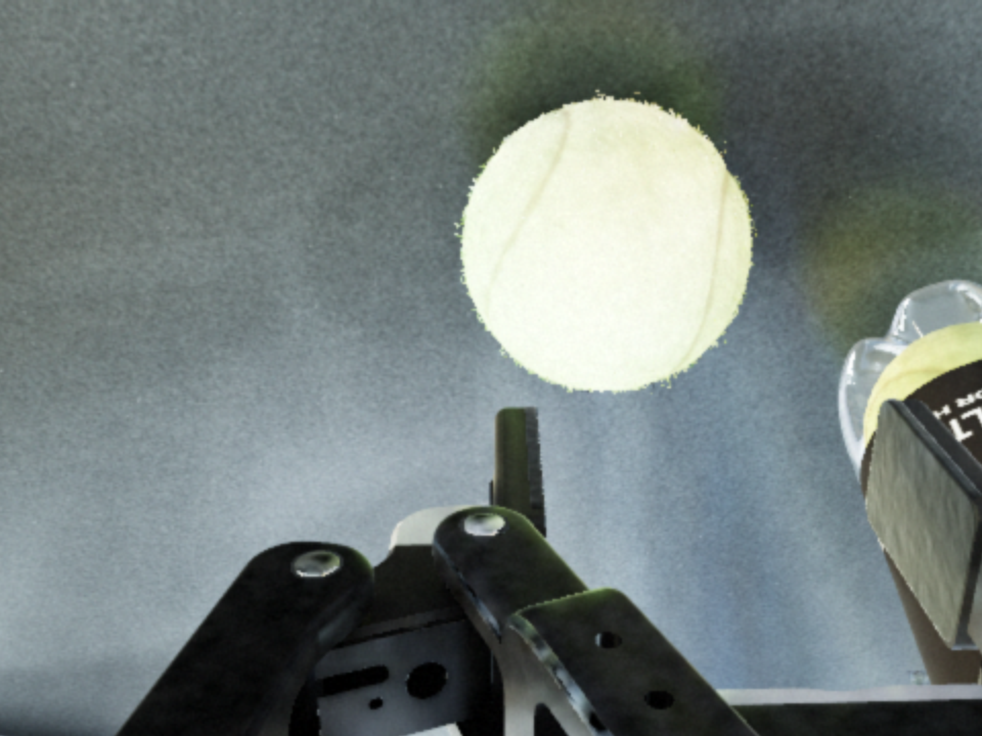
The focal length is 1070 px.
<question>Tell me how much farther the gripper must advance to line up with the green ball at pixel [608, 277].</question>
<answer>The approach-axis offset between the TCP and the green ball at pixel [608, 277] is 0.061 metres.</answer>
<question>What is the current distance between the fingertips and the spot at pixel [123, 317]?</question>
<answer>The straight-line distance between the gripper tips and the spot at pixel [123, 317] is 0.199 metres.</answer>
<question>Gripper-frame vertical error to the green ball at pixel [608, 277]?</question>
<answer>The TCP, moving up or down in the tool frame to center on the green ball at pixel [608, 277], needs to go 0.011 metres up.</answer>
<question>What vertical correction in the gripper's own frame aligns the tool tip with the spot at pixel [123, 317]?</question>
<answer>The up/down offset of the spot at pixel [123, 317] from the tool axis, in the tool frame, is 0.023 metres down.</answer>
